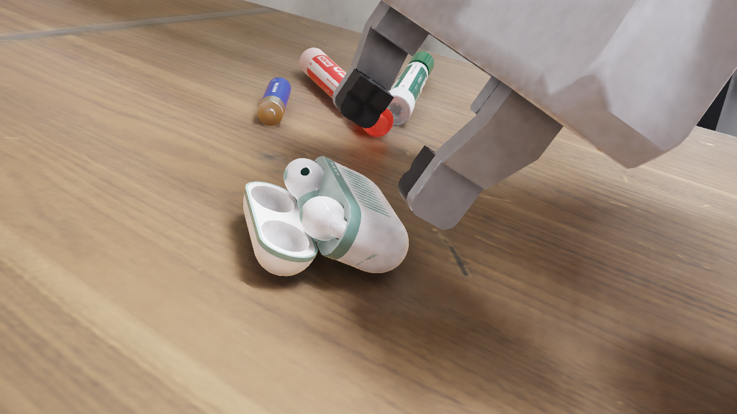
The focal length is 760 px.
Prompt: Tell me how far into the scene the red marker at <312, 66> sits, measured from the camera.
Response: The distance between the lens and the red marker at <312, 66> is 18.8 inches.

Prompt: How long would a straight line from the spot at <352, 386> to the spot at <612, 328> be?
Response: A straight line from the spot at <352, 386> to the spot at <612, 328> would be 3.8 inches long.

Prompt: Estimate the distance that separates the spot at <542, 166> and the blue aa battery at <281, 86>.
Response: A string stretched from the spot at <542, 166> to the blue aa battery at <281, 86> would measure 5.9 inches.

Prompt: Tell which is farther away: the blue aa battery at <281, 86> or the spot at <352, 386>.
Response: Measured from the camera, the farther of the blue aa battery at <281, 86> and the spot at <352, 386> is the blue aa battery at <281, 86>.

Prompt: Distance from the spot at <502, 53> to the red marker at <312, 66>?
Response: The segment joining the red marker at <312, 66> and the spot at <502, 53> has a length of 11.3 inches.

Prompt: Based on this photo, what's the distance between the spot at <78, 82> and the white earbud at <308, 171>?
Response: Taking depth into account, the spot at <78, 82> and the white earbud at <308, 171> are 8.7 inches apart.

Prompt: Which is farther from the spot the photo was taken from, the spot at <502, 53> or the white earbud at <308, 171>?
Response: Between the spot at <502, 53> and the white earbud at <308, 171>, the greater distance from the camera belongs to the white earbud at <308, 171>.

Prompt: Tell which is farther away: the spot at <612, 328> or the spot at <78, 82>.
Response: Out of the spot at <612, 328> and the spot at <78, 82>, the one further from the camera is the spot at <78, 82>.

